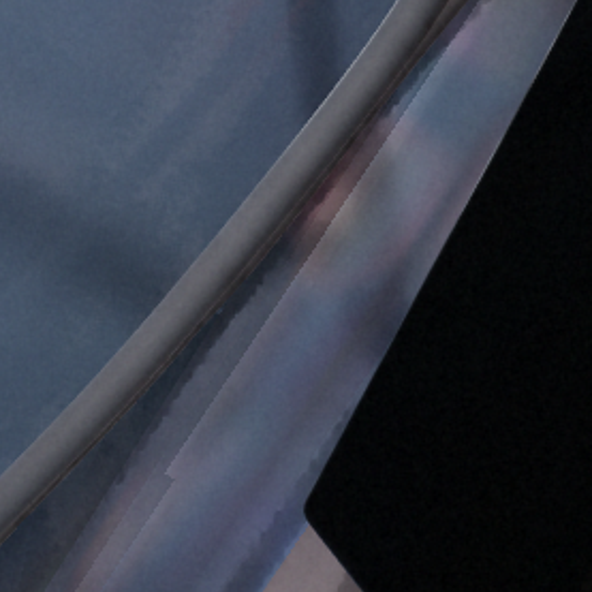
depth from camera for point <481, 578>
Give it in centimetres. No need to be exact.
Looking through the camera, point <481, 578> is about 10 cm away.

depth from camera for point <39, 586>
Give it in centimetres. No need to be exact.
Looking through the camera, point <39, 586> is about 20 cm away.

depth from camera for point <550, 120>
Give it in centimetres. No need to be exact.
Looking through the camera, point <550, 120> is about 12 cm away.

